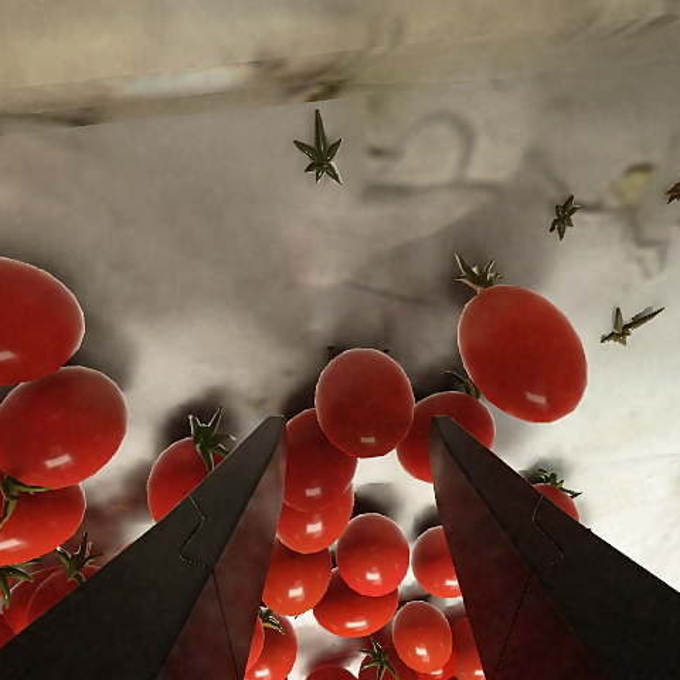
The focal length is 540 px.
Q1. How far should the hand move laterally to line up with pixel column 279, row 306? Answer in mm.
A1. That's 19 mm to the left.

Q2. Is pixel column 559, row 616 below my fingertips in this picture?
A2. Yes.

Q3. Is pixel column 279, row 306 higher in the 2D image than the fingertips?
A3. Yes.

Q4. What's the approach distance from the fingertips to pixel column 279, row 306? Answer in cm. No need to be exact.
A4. Estimated 2 cm.

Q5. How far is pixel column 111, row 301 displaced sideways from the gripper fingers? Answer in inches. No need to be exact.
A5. My estimate is 2 in to the left.

